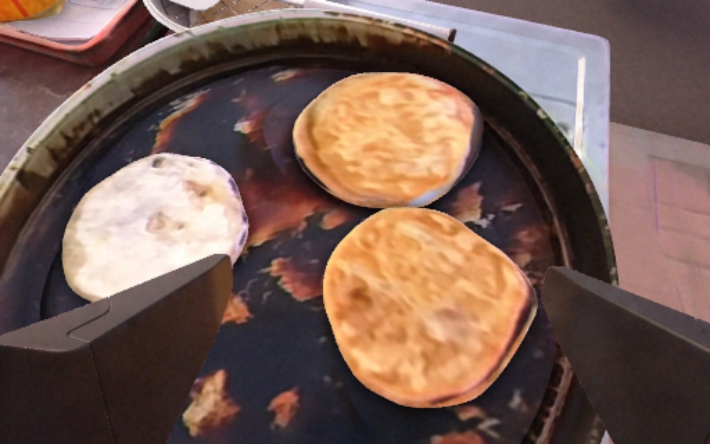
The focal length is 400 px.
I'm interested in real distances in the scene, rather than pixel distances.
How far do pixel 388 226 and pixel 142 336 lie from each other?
0.321 meters

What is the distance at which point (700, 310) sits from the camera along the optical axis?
3.794ft

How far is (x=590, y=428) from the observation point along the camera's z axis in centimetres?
28.4

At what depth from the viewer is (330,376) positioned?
341mm

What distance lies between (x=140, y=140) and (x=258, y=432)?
330 mm

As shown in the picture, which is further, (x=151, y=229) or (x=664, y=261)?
(x=664, y=261)

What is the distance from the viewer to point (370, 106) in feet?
1.441

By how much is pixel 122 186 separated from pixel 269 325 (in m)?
0.211

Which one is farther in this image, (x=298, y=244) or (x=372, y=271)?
(x=298, y=244)

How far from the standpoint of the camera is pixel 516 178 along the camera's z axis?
0.421 m

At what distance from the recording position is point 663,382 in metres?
0.072

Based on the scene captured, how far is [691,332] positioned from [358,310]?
0.290 m

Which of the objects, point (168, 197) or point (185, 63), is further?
point (185, 63)

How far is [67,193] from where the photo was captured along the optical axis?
1.347 ft

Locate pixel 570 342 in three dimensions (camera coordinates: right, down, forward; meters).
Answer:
(0.052, 0.029, 0.096)

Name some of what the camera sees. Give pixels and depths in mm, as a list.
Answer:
- golden pancake (444, 312): 349 mm

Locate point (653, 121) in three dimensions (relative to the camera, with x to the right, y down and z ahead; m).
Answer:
(1.207, -0.406, 1.607)

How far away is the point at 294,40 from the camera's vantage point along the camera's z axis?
477 millimetres
